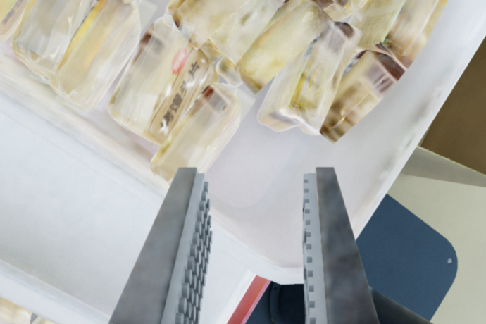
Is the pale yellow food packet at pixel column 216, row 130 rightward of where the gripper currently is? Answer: nope
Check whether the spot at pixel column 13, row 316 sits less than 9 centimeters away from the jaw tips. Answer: nope
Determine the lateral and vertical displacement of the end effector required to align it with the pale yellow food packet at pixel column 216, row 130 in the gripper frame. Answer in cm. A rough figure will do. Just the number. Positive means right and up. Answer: -2, -4
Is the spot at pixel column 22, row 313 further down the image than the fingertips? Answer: yep
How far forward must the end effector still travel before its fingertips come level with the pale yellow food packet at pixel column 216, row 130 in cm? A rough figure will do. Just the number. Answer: 12
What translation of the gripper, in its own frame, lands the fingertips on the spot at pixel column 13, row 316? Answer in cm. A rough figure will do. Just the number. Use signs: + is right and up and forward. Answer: -12, -11, 8
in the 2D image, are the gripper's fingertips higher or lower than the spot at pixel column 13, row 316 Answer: higher
